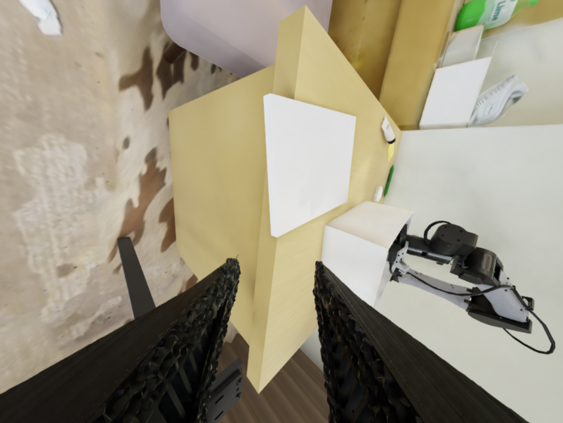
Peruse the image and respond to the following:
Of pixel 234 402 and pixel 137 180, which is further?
pixel 137 180

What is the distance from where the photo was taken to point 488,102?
593 mm

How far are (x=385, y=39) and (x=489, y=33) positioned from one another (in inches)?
17.29

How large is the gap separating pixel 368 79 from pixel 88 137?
55.78 inches

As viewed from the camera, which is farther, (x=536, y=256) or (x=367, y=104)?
(x=536, y=256)

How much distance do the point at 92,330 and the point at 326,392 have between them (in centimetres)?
139.7

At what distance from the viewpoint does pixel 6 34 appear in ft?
1.49

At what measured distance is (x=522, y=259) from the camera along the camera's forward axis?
57.8 centimetres

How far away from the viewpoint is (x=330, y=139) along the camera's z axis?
0.34 m

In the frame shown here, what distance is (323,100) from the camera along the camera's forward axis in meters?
0.30

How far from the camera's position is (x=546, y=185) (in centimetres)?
53.2

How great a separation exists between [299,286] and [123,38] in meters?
1.02

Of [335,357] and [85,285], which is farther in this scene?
[85,285]

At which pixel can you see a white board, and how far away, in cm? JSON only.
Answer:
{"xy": [312, 179], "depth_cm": 32.7}

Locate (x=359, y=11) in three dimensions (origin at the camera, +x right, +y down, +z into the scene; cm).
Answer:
(48.0, -122.1, 103.5)

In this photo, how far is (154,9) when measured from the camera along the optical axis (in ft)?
2.07

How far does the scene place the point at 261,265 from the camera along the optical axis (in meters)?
0.35

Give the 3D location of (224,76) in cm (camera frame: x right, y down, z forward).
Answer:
(-29.1, -68.1, 85.6)
